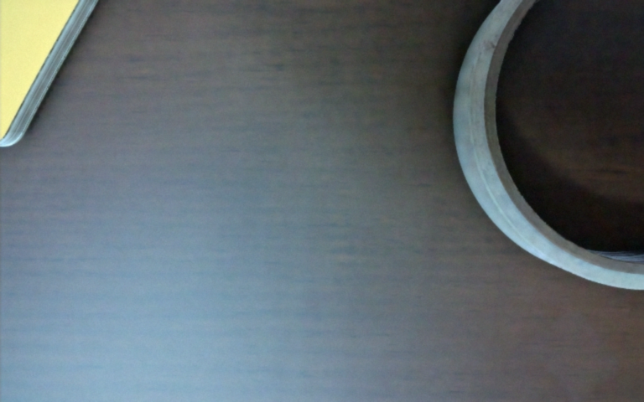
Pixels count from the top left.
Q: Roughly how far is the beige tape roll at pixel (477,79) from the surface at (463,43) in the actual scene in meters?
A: 0.028
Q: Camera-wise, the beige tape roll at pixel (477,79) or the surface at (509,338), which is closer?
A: beige tape roll at pixel (477,79)
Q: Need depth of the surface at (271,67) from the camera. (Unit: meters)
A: 0.194
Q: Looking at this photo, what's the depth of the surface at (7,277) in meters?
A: 0.200
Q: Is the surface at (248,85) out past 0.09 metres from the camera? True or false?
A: True.
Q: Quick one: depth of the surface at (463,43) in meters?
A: 0.192
